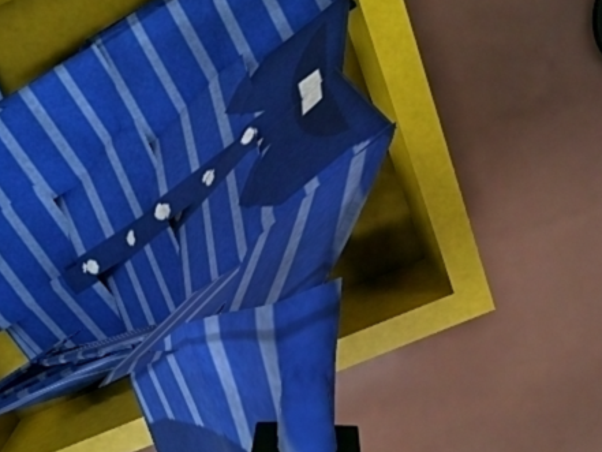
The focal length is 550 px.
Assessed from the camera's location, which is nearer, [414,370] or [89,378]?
[89,378]

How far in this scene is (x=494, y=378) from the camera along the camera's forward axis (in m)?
0.444

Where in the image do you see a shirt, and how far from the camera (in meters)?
[262,150], 0.265 meters

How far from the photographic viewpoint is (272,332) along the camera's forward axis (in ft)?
0.424

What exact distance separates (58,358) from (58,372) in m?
0.023

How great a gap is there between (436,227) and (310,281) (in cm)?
20.1

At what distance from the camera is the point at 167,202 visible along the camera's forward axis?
31.4cm

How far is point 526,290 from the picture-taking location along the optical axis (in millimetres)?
422

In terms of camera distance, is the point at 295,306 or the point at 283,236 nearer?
the point at 295,306

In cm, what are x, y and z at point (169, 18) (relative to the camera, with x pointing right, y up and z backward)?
(-7.6, 12.1, -32.8)

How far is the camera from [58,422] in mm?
389

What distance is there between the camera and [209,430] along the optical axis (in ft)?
0.594

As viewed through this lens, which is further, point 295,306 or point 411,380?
point 411,380

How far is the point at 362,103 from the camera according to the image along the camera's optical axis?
0.705 feet

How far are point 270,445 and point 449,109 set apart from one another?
30.9cm

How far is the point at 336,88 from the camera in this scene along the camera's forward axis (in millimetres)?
238

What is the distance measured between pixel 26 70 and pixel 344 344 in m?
0.260

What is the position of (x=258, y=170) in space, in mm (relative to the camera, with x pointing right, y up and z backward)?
(-20, 26, -258)
